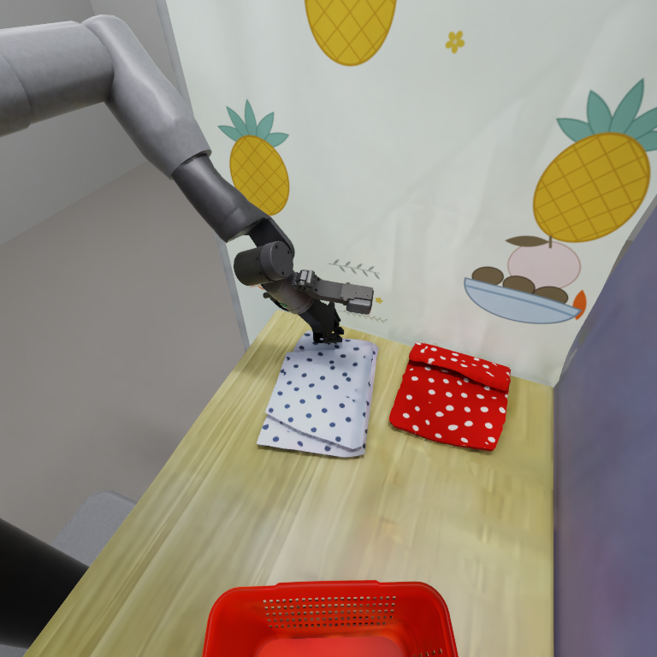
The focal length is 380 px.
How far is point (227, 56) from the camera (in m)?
0.582
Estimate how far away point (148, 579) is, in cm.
51.9
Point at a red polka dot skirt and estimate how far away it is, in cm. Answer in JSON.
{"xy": [461, 389], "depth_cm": 71.0}
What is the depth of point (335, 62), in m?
0.533
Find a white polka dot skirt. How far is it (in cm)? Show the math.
Position in the image: (333, 388)
Edge pixels: (274, 386), (371, 401)
Size in pixels = sqrt((371 - 274)**2 + (401 - 386)**2) = 98 px
Physical size ~ 18.2 cm
Depth = focal length * physical size / size in pixels = 380 * 18.2 / 98 = 70.6 cm
